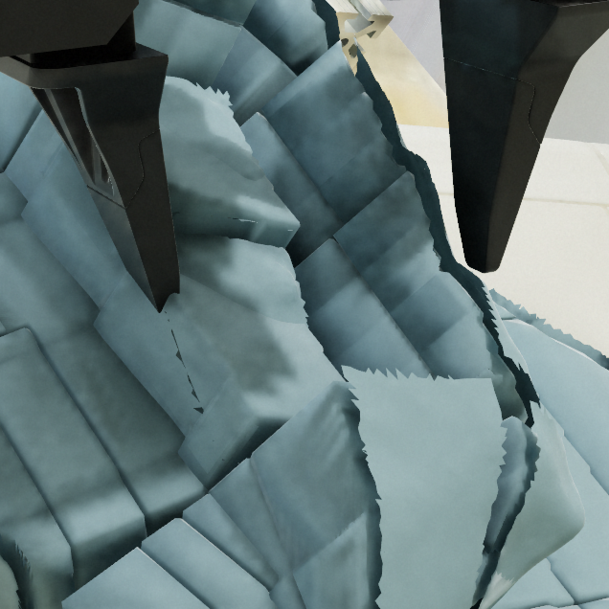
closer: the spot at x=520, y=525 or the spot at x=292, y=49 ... spot at x=520, y=525
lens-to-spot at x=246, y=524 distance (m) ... 0.462
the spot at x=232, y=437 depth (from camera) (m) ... 0.469
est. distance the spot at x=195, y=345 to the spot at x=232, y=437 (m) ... 0.026
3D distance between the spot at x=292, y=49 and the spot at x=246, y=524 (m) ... 0.165
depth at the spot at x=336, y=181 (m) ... 0.545
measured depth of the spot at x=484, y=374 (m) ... 0.492
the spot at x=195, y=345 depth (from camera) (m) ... 0.483
